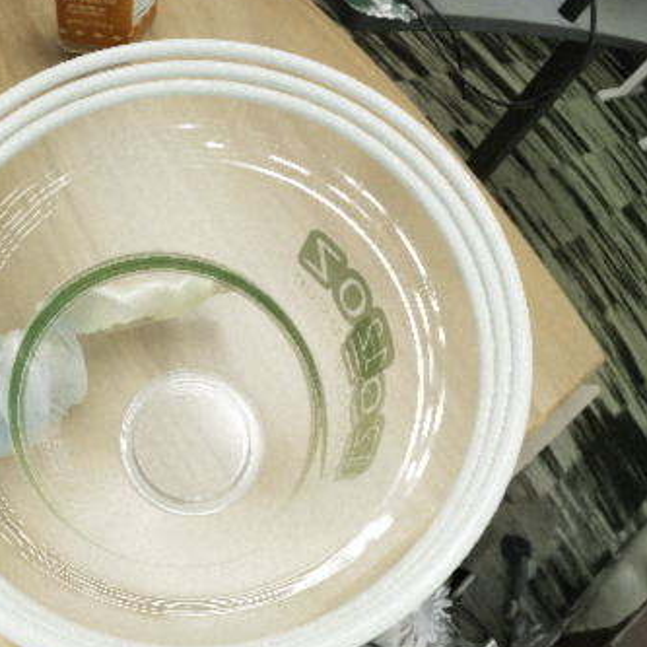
Check which of the clear plastic container located at x=236, y=455 and the surface at x=506, y=568 is farther from the camera.
A. the clear plastic container located at x=236, y=455
B. the surface at x=506, y=568
B
Find which of the surface at x=603, y=544 and the surface at x=442, y=644 lies farther from the camera.
A. the surface at x=442, y=644
B. the surface at x=603, y=544
B
Check: the surface at x=519, y=201 nearer than 100 centimeters to camera?
A. No
B. Yes
A
Measure the straight-line distance from the surface at x=603, y=544 to the clear plastic container located at x=236, y=455.
A. 164 centimeters
B. 80 centimeters
C. 235 centimeters
D. 114 centimeters
A
If you measured straight from the surface at x=587, y=393 to the surface at x=585, y=488 with a ruler, what would you get?
A. 298 centimeters
B. 145 centimeters
B
What's the distance to the surface at x=587, y=393 from the camera position?
A. 41 centimeters
B. 13 centimeters
C. 23 centimeters
C
depth of the surface at x=585, y=488
A. 285 centimeters
B. 141 centimeters
C. 574 centimeters
D. 70 centimeters
B
distance camera the surface at x=597, y=445
A. 149 centimeters
B. 21 centimeters
C. 78 centimeters
D. 41 centimeters
A
